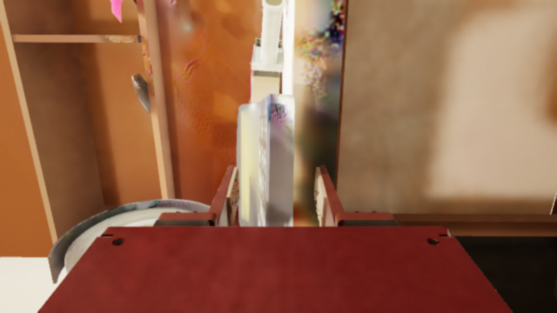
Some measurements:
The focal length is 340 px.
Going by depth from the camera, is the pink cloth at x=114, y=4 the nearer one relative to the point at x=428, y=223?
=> Yes
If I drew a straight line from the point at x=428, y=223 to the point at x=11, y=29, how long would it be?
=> 127.4 cm
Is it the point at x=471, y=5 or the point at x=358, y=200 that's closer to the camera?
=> The point at x=471, y=5
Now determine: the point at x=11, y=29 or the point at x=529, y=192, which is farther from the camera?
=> The point at x=529, y=192
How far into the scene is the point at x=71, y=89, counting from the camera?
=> 113.2 cm
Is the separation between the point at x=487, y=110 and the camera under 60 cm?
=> No
